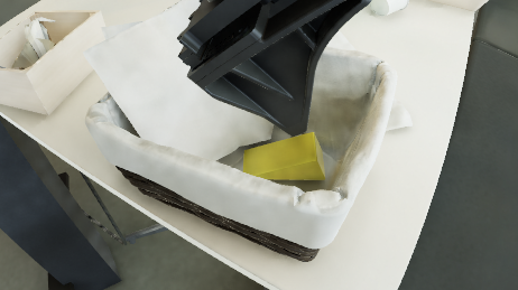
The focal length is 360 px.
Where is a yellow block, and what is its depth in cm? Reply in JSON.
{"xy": [305, 151], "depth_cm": 26.2}
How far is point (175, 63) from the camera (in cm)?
26.3
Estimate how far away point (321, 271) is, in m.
0.242
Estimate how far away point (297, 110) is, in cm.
20.9
